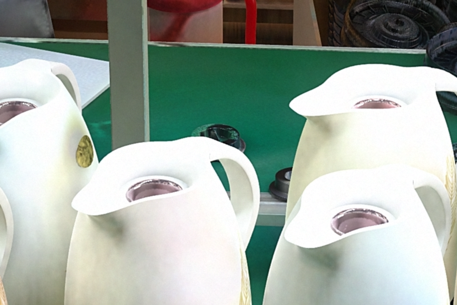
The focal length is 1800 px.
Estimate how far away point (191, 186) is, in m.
1.325
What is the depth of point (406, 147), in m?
1.437
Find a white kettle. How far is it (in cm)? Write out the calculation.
Position in the image: (161, 203)
Opposite edges: (65, 279), (250, 285)
Apparent span = sqrt((250 - 65)**2 + (285 - 279)**2) = 185 px
True span ~ 14.1 cm
Depth = focal length * true span / apparent span = 1800 * 14.1 / 185 = 137.2 cm
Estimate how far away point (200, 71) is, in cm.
192.3
